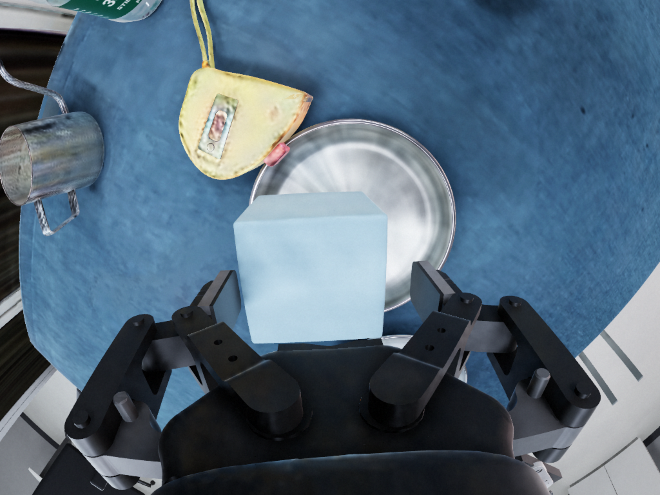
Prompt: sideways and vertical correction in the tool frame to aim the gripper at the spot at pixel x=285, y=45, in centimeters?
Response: Left by 2.3 centimeters / up by 13.2 centimeters

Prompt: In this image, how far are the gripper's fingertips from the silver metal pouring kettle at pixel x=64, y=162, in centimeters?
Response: 20.8 centimeters

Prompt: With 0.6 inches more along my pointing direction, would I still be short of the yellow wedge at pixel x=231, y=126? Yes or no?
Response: Yes

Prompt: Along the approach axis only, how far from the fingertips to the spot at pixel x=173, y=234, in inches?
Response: 3.3 inches

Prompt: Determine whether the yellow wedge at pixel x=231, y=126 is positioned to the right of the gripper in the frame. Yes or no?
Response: No

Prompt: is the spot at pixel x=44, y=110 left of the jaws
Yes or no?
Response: Yes

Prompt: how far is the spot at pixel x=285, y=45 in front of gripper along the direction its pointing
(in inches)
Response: 2.5 inches

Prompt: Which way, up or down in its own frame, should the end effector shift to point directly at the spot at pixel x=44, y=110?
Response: Up

